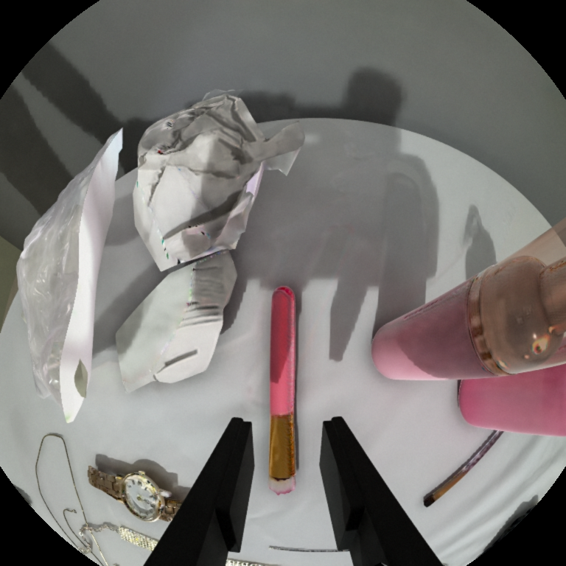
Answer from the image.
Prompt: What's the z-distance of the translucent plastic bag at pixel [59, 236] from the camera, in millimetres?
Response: 74 mm

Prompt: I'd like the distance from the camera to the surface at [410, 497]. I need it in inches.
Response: 3.5 in

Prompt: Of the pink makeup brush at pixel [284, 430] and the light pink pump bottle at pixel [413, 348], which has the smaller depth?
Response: The light pink pump bottle

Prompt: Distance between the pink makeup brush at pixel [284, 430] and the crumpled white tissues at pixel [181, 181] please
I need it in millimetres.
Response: 133 mm

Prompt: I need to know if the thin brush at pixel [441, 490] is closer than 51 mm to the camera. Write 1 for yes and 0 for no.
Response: 0

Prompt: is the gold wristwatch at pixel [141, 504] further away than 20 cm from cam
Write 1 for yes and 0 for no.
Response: 0

